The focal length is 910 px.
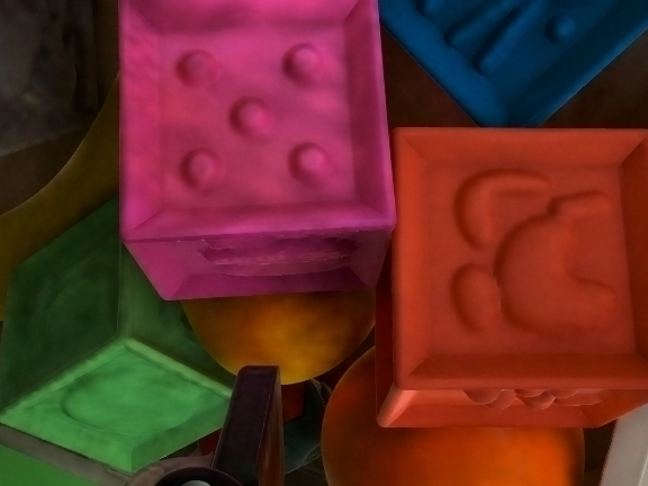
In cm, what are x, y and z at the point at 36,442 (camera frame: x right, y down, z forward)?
(-9.6, 6.7, 30.5)

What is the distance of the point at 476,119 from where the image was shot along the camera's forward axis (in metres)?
0.194

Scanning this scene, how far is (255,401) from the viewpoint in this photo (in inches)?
5.51

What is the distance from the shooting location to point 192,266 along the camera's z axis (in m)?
0.211

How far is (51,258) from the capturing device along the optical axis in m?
0.279

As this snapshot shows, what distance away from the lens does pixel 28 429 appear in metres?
0.261

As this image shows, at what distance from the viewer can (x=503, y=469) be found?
21.7 cm

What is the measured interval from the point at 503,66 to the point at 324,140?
0.136 ft

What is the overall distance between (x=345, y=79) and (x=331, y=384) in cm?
14.1

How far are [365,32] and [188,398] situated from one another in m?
0.124

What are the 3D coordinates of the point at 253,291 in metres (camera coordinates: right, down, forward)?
(-0.017, 0.012, 0.224)

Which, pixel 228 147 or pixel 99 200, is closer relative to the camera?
pixel 228 147

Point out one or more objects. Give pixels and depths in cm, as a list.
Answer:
- red cube (548, 263): 17.8 cm

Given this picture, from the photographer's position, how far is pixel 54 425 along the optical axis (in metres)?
0.266

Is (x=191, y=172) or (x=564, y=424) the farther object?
(x=564, y=424)

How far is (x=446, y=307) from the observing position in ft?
0.583
